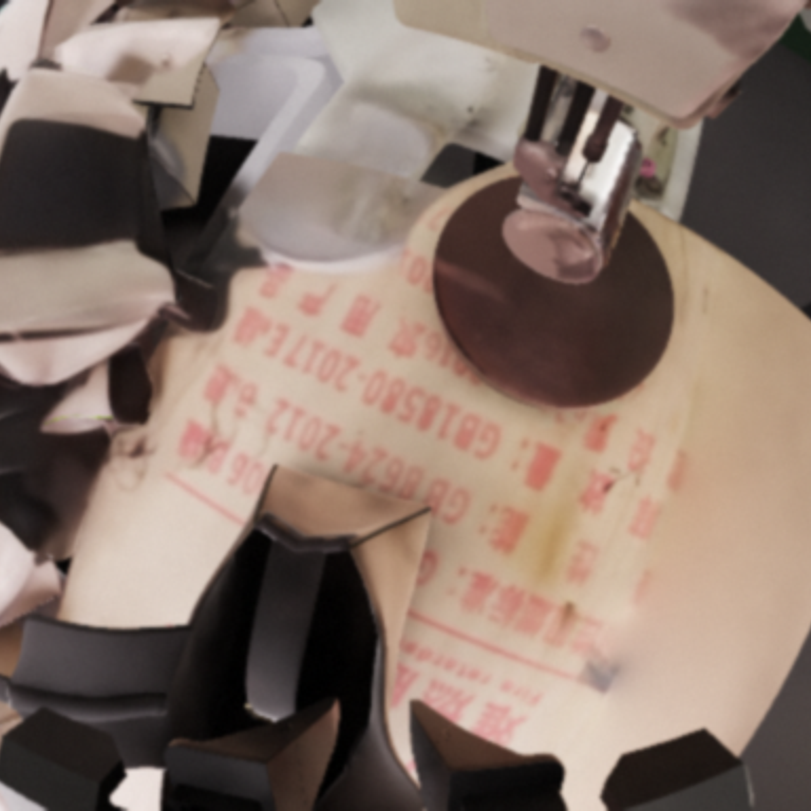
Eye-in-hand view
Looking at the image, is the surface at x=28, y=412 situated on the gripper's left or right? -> left
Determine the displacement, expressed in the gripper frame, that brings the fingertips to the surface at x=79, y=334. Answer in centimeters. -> 22.2 centimeters to the left; 17.5 centimeters up; 10.2 centimeters forward
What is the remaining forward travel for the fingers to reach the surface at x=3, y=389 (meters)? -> 0.112 meters
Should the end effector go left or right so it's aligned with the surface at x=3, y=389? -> left
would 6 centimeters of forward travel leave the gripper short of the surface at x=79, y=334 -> yes
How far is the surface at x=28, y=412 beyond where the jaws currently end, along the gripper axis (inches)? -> 4.9 inches
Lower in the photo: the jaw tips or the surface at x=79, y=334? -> the jaw tips
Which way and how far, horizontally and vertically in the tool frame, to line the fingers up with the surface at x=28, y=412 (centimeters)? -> 29.9 centimeters to the left; 11.9 centimeters up
